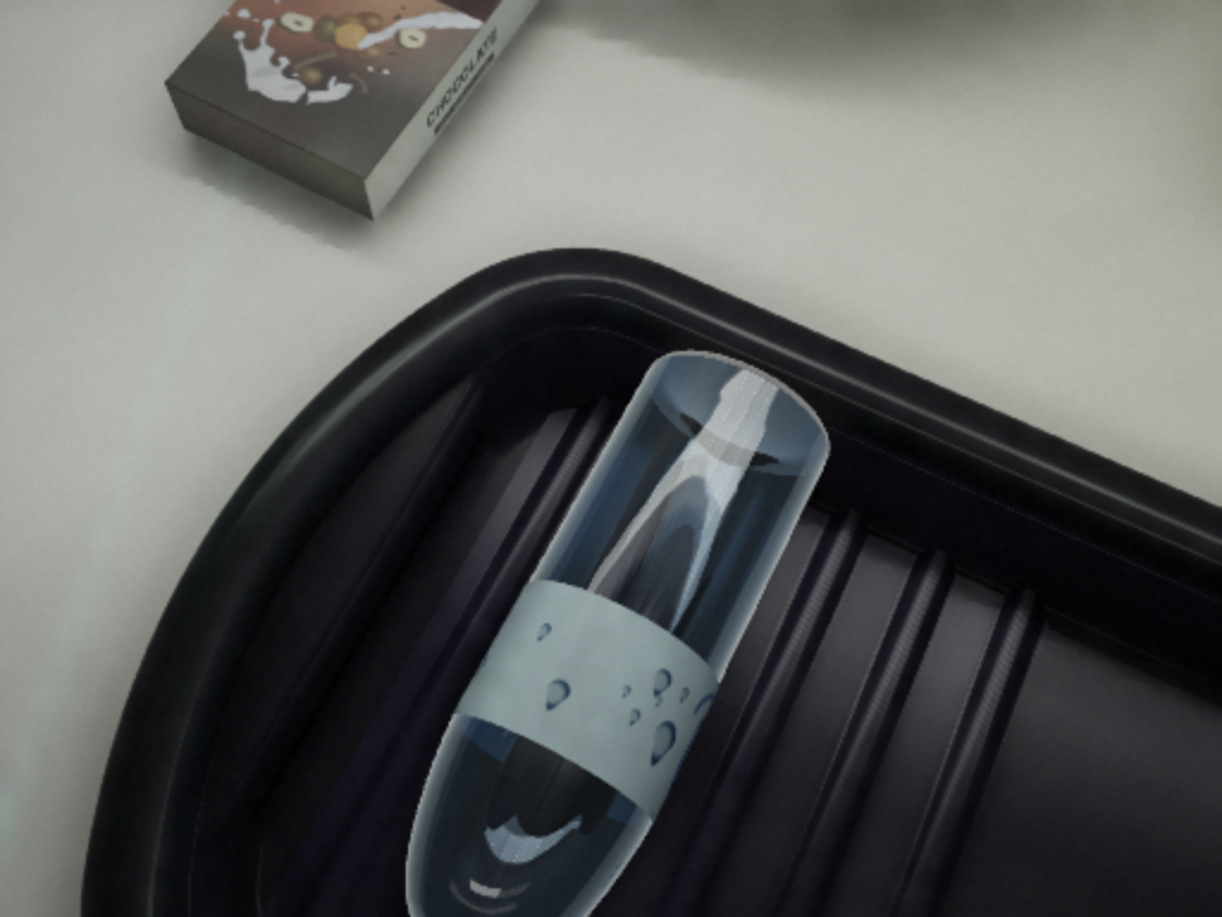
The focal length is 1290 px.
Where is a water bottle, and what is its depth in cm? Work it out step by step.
Position in the image: (576, 758)
Edges: (513, 608), (711, 703)
Size in pixels = sqrt((711 - 513)^2 + (703 - 608)^2) = 220 px
Actual size ≈ 3.5 cm
Depth = focal length * actual size / size in pixels = 1290 * 3.5 / 220 = 20.5 cm
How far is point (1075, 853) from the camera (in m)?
0.22
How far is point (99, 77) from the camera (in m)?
0.28
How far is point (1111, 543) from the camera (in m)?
0.22
